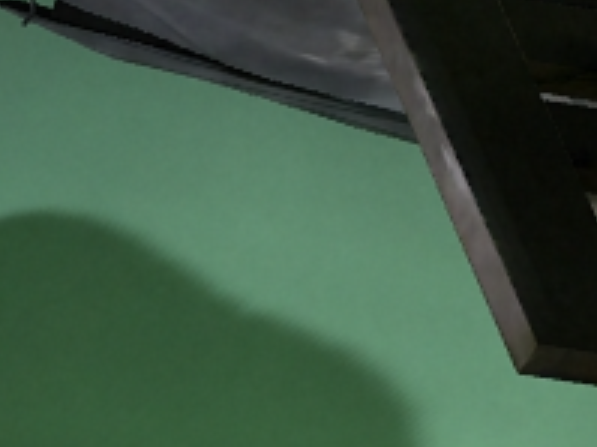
<question>Quick one: depth of point (331, 292)?</question>
<answer>3.01m</answer>
<question>Depth estimate for point (466, 52), please.</question>
<answer>2.23m</answer>
<question>Is point (196, 337) more than 5m from where the picture was taken?</question>
<answer>no</answer>
<question>Estimate how far from the lens point (532, 94) is.</question>
<answer>2.23m</answer>
